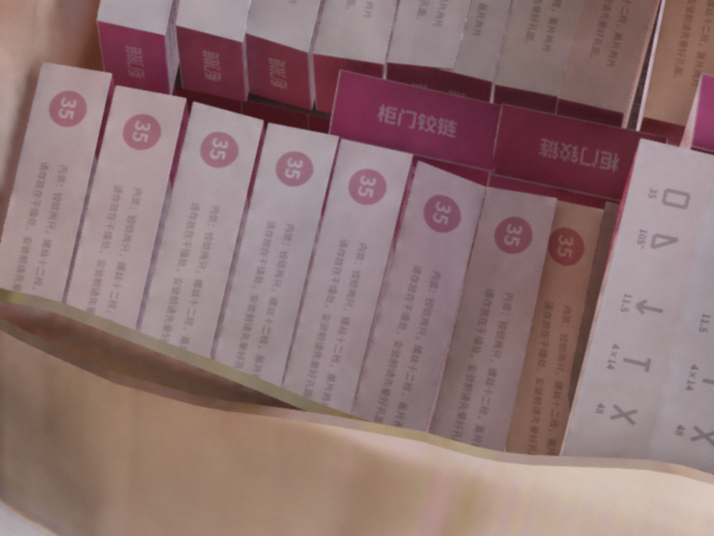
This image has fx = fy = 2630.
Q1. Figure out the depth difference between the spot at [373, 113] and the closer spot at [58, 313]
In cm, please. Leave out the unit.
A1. 15.7

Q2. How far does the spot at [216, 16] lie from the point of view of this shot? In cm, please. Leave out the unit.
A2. 100.1

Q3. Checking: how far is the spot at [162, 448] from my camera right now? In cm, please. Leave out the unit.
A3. 85.4

